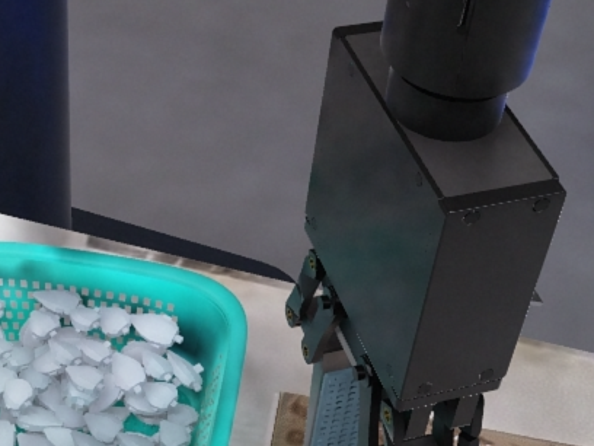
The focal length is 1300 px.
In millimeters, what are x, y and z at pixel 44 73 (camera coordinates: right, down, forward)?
(-170, -101, 870)

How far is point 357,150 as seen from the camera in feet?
1.416

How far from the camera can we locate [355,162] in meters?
0.434

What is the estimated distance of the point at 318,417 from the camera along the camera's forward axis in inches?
21.61

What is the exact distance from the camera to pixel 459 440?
18.74 inches

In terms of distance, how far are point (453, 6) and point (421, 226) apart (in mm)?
70

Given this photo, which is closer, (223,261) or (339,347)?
(339,347)

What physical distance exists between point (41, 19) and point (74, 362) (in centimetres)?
31.3

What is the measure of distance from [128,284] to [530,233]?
0.894ft

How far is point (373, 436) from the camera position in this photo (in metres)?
0.476

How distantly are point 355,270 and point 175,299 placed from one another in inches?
7.34

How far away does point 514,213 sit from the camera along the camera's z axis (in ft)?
1.263

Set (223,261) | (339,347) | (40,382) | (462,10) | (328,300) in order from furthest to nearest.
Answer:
(223,261) > (40,382) > (339,347) > (328,300) > (462,10)

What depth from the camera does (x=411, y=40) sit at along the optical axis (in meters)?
0.374

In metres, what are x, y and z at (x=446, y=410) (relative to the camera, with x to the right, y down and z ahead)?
(0.053, 0.066, 0.461)

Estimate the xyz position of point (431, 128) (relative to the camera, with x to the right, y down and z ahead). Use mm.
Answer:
(41, -28, 395)

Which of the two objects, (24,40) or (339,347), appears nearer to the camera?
(339,347)

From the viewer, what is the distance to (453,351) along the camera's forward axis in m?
0.424

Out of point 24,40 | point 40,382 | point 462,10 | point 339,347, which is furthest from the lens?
point 24,40

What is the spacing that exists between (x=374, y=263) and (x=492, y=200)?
0.065 meters

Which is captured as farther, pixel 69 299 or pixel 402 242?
pixel 69 299

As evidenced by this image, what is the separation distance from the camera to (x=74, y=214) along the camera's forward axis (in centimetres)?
140.3

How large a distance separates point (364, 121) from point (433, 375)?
0.283ft
